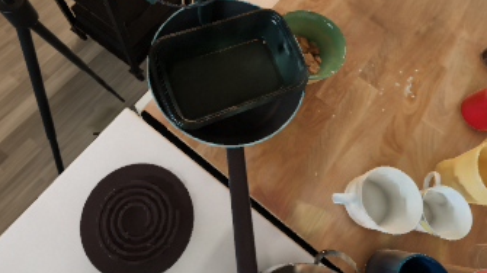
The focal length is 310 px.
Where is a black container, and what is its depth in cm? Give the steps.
Pixel: (221, 83)
Edges: (157, 90), (296, 40)
Size in pixels = √((296 - 157)² + (90 - 40)²) = 148 px
True size ≈ 22.3 cm
Distance = focal length · true size / size in pixels = 310 · 22.3 / 148 = 46.7 cm
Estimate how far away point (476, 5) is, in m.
0.771
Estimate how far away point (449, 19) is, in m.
0.747
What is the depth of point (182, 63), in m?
0.497
